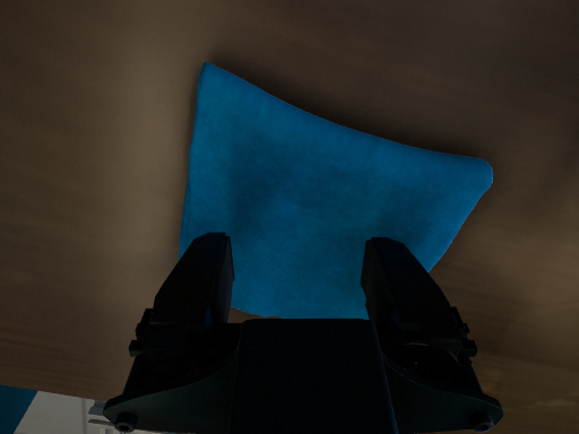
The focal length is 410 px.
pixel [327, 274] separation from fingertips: 27 millimeters
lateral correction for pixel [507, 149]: 81 millimeters to the right
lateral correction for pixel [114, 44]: 63 millimeters to the left
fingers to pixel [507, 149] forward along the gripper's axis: 23 millimeters
